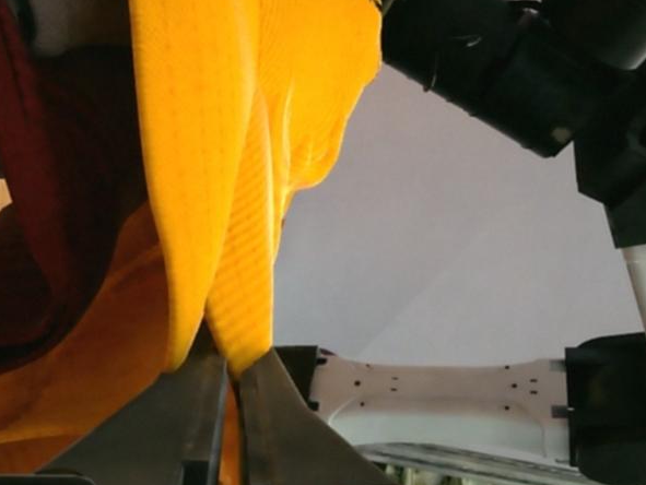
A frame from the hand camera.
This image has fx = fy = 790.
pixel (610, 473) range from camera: 57.6 cm
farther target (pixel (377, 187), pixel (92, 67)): pixel (377, 187)
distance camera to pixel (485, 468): 107.2 cm
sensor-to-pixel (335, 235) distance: 94.7 cm
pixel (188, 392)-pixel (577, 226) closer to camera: pixel (188, 392)
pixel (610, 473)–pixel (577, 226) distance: 38.8 cm
